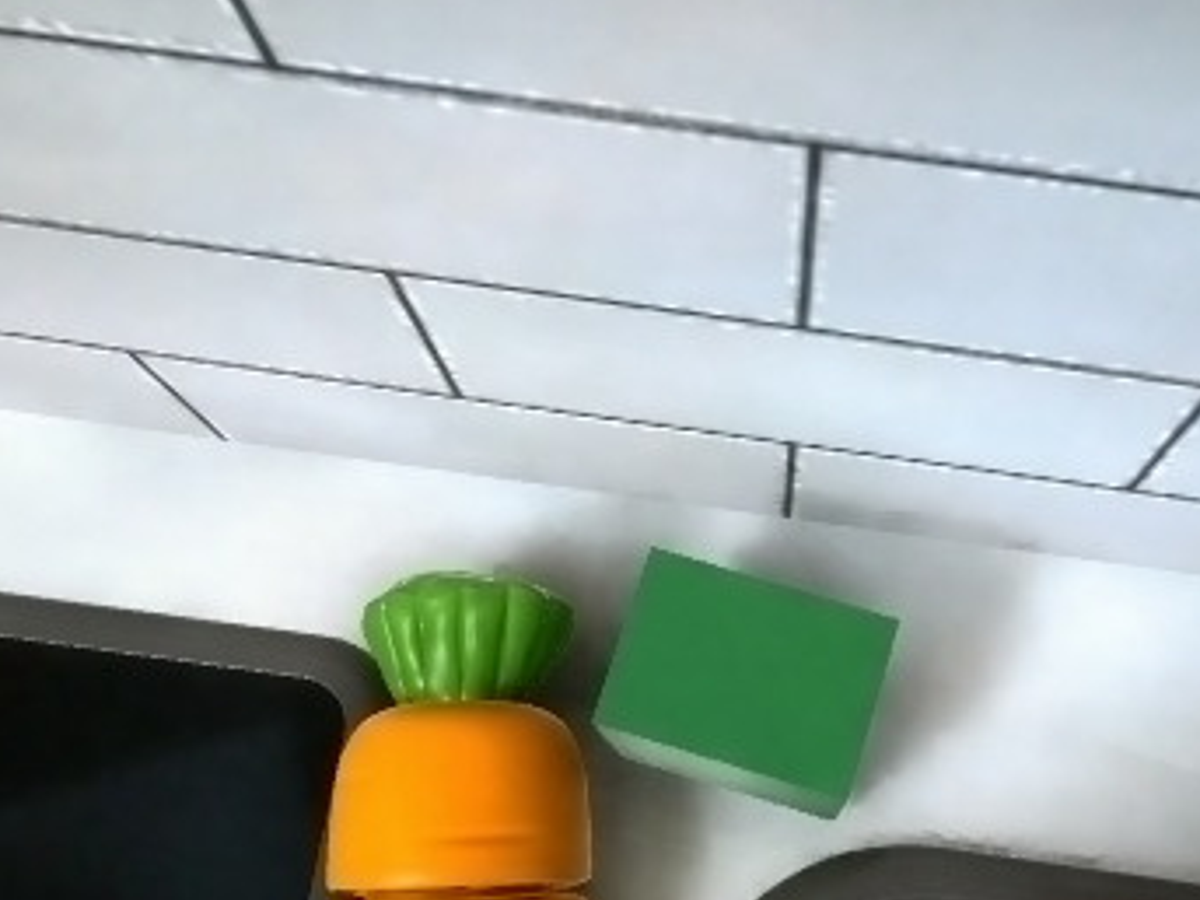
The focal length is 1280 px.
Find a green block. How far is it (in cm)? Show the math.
Pixel: (711, 702)
Opposite edges: (616, 646), (870, 721)
Span in pixels = √((870 − 616)² + (721 − 646)²) = 265 px
Actual span ≈ 3.6 cm
Depth = focal length × actual span / span in pixels = 1280 × 3.6 / 265 = 17.4 cm
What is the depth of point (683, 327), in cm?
15.5
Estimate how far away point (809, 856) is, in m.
0.208
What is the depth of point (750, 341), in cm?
15.6
